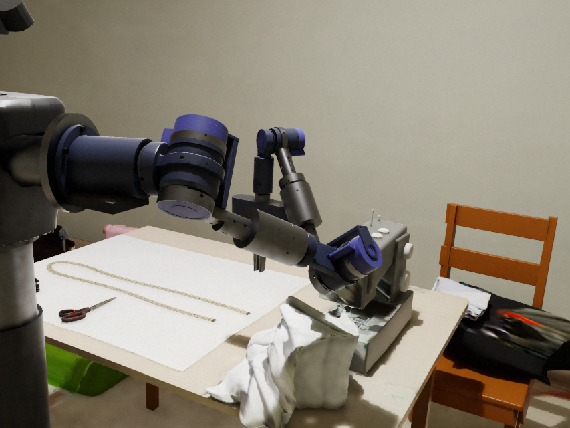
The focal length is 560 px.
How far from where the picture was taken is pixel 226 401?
1187 millimetres

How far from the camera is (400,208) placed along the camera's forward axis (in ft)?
10.22

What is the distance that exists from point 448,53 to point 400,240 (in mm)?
1667

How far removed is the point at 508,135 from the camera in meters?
2.77

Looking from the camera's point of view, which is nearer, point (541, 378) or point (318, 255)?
point (318, 255)

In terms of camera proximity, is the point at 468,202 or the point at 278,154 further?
the point at 468,202

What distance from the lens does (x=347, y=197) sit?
3.26 m

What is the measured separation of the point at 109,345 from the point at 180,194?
699 millimetres

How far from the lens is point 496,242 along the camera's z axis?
290.7 cm

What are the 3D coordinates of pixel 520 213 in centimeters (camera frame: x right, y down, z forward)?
(118.9, -0.2, 282.0)

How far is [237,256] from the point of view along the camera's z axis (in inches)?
82.52

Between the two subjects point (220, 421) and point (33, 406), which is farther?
point (220, 421)

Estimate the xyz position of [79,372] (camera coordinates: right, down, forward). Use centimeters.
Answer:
(-95.2, 73.4, 259.1)

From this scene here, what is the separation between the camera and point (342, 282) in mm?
1128

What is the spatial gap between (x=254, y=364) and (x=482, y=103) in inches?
82.60

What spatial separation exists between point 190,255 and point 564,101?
74.03 inches

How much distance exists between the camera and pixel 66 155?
93.8 centimetres
